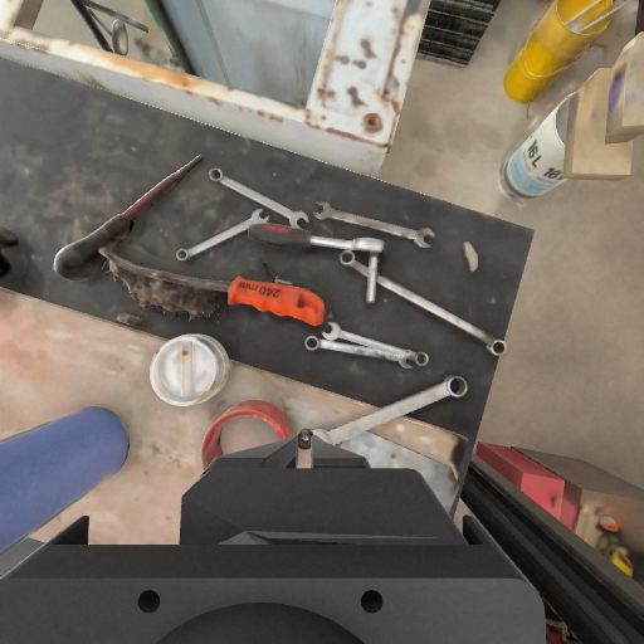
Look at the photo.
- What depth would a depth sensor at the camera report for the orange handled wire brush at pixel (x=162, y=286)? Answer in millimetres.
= 206
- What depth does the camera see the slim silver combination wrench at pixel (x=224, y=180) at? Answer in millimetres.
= 227
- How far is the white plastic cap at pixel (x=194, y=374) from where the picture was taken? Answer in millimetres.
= 197
